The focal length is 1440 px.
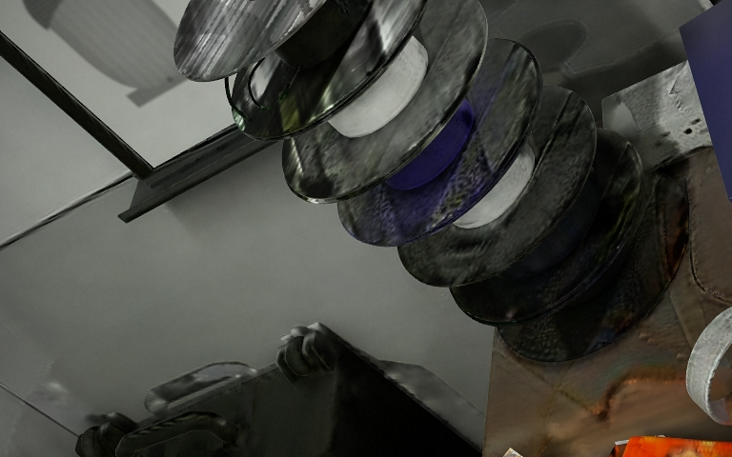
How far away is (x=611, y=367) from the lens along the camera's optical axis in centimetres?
117.2

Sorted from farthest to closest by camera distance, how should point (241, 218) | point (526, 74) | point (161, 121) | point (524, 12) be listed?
point (241, 218) > point (161, 121) > point (524, 12) > point (526, 74)

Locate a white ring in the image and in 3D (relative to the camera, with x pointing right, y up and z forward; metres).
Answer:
(717, 329), at (0.243, -0.070, 0.994)

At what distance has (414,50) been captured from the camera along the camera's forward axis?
3.546ft

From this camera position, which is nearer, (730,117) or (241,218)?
(730,117)

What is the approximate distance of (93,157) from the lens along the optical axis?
1537 millimetres

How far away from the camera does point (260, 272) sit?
1.652m

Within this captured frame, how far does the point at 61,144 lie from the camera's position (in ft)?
5.012

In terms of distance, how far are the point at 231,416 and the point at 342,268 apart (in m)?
0.278

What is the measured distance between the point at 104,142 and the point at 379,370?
1.605ft

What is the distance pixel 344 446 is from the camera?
64.51 inches

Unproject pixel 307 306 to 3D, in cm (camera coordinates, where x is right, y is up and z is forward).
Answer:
(-6.9, -9.1, 168.8)

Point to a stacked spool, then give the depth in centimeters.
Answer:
(603, 222), 116.9 centimeters

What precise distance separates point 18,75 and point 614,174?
62.7 cm

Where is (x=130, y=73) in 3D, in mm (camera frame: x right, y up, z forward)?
(-230, 151, 1400)

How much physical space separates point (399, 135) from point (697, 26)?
234mm

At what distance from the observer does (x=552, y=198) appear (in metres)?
1.125

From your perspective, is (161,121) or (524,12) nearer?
(524,12)

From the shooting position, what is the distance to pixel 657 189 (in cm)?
125.6
